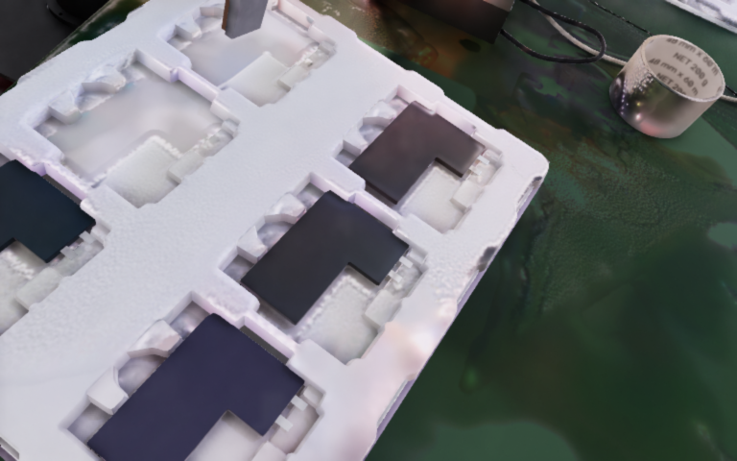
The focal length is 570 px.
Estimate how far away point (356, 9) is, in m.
0.58
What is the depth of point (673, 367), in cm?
44.5
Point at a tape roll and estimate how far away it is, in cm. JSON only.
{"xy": [670, 94], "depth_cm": 53.2}
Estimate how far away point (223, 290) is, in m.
0.29
